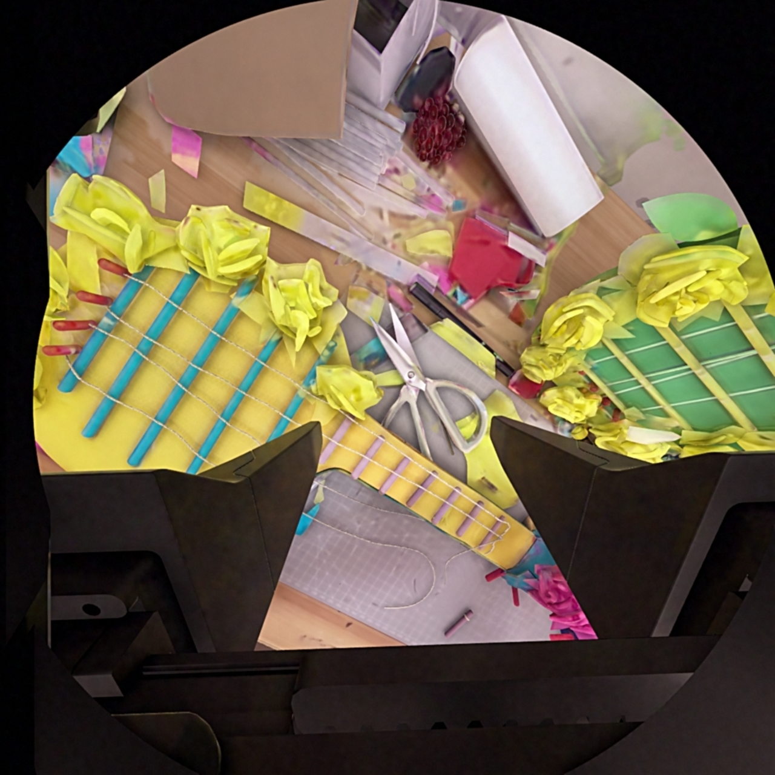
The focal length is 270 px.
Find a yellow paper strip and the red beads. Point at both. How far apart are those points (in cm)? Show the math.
Yellow paper strip: pixel (470, 346), depth ≈ 27.5 cm
Red beads: pixel (436, 125), depth ≈ 25.2 cm
Offset in the image plane ≈ 20.4 cm
Depth offset = 27.5 − 25.2 = 2.3 cm
Total distance = √(offset in the image plane² + depth offset²) = √(20.4² + 2.3²) = 20.5 cm
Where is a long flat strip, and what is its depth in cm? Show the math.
Location: (268, 208)
Opposite edges: (244, 194), (435, 287)
Apparent span = √((435 − 244)² + (287 − 194)²) = 212 px
True span ≈ 18.9 cm
Distance from the camera = focal length × true span ÷ apparent span = 270 × 18.9 ÷ 212 = 24.1 cm
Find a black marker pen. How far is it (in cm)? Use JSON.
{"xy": [510, 370], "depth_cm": 28.1}
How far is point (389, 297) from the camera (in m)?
0.268
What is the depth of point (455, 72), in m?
0.259
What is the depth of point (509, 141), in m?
0.238
